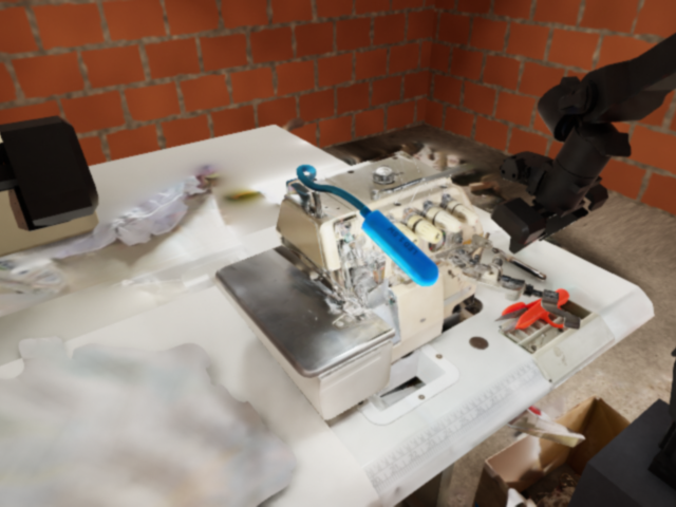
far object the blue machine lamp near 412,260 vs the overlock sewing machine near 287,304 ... The overlock sewing machine
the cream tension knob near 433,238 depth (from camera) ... 50 centimeters
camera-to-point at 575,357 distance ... 62 centimeters
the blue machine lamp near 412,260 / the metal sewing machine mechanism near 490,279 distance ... 17 centimeters
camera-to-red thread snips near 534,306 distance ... 66 centimeters
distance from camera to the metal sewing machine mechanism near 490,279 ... 54 centimeters
